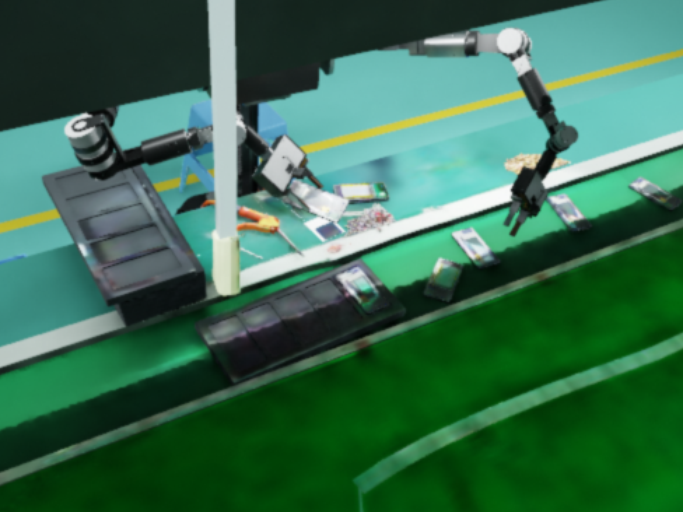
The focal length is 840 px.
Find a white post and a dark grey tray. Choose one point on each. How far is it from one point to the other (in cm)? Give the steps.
White post: pixel (221, 65), depth ≈ 176.1 cm
Dark grey tray: pixel (269, 329), depth ≈ 219.8 cm
Offset across the image ≈ 59.0 cm
Depth offset = 219.8 - 176.1 = 43.7 cm
Straight-line distance = sqrt(offset across the image^2 + depth offset^2) = sqrt(59.0^2 + 43.7^2) = 73.4 cm
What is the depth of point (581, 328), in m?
2.31
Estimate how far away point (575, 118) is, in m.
3.04
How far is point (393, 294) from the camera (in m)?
2.36
